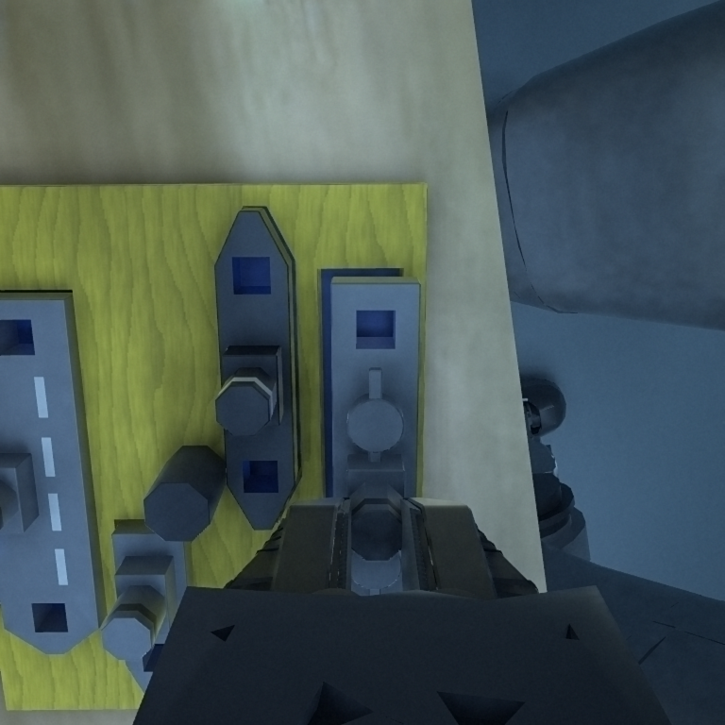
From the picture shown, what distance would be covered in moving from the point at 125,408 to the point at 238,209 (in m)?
0.050

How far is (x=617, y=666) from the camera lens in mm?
55

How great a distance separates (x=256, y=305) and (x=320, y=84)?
48mm

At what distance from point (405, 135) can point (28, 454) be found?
105 mm

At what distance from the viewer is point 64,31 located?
0.155 meters

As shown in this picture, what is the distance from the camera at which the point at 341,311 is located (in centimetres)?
14.5

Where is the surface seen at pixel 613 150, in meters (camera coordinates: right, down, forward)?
(0.072, -0.061, 0.218)

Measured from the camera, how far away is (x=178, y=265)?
0.159 metres

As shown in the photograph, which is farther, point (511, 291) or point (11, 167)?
point (511, 291)

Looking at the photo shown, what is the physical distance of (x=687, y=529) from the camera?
925 millimetres

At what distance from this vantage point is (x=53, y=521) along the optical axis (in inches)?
6.65

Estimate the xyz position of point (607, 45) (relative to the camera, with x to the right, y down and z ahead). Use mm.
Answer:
(75, -97, 235)

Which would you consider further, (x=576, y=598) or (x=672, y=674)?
(x=672, y=674)

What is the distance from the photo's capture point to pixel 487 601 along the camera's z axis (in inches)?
2.41

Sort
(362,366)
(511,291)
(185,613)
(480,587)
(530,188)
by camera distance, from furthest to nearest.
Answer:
1. (511,291)
2. (530,188)
3. (362,366)
4. (480,587)
5. (185,613)

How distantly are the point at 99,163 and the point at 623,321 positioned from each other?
77.6cm

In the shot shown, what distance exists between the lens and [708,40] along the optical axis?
19.4 cm
